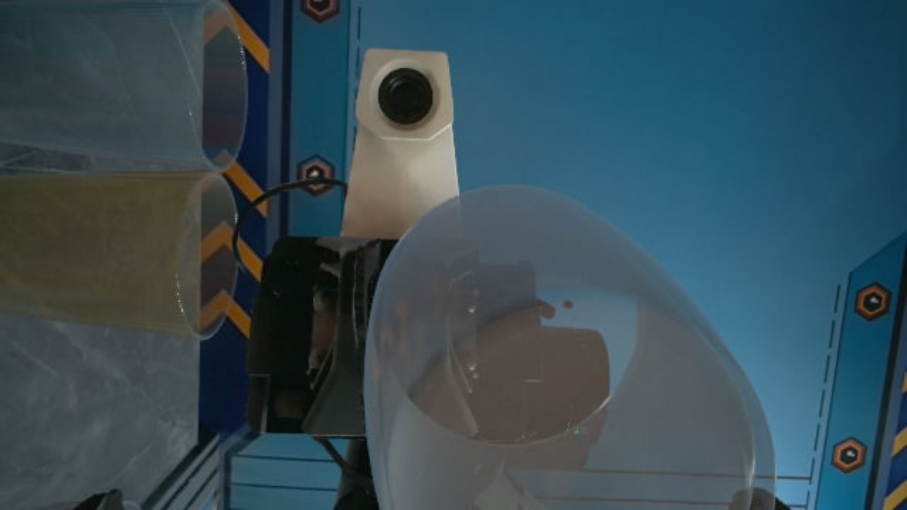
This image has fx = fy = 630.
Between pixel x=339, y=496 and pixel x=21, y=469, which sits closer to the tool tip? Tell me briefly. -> The nearer one: pixel x=339, y=496.
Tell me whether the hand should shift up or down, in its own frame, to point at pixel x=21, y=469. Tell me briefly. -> It's down.
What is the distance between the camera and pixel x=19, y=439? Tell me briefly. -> The camera is 39.2 cm from pixel x=19, y=439.
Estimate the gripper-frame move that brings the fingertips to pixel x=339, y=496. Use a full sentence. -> Move the gripper 5.0 cm to the left, 18.8 cm down and 15.2 cm forward.
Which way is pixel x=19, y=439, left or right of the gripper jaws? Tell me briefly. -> From what I can see, left.
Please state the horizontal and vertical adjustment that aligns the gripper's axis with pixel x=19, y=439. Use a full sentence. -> The gripper should go 26.0 cm to the left and 21.7 cm down.
